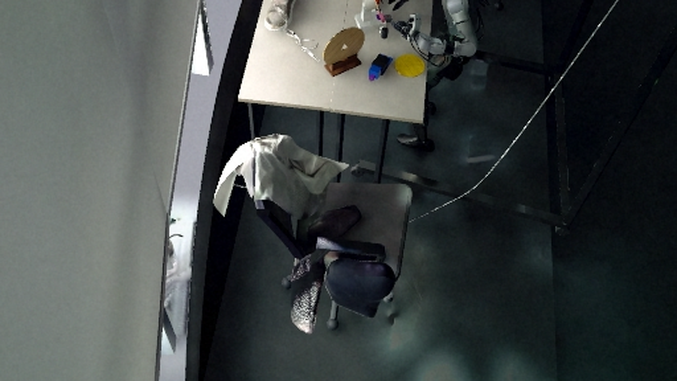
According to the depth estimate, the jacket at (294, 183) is 9.7 feet from the camera.
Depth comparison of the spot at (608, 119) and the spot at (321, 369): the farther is the spot at (608, 119).
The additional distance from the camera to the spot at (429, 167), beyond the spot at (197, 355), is 2.2 feet.
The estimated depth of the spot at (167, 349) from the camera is 9.1 feet.
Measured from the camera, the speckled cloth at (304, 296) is 9.4 feet away.
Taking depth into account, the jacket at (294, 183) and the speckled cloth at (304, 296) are 1.5 feet apart.
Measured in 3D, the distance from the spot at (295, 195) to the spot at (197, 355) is 2.8 feet.
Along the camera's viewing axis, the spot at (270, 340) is 10.9 feet out.
